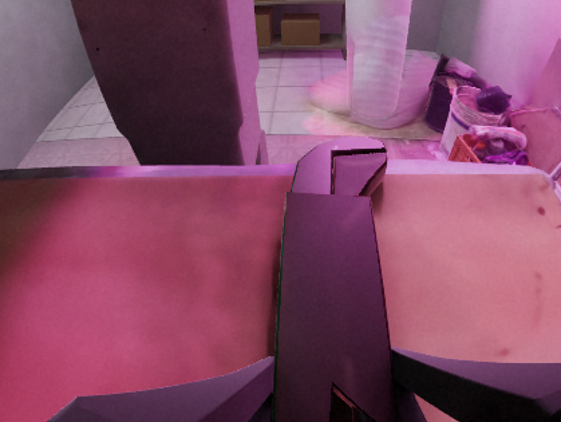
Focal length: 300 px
Query: Ranking the pipe wrench at (348, 353) and the plastic crate at (457, 154) by distance from the camera, which comes out farther?
Result: the plastic crate
Query: I'd like to know which is nearer the camera: the standing roll at (374, 95) or the spot at pixel (277, 347).
Result: the spot at pixel (277, 347)
Query: Which one's nearer, the spot at pixel (204, 81) or the spot at pixel (276, 383)?
Result: the spot at pixel (276, 383)
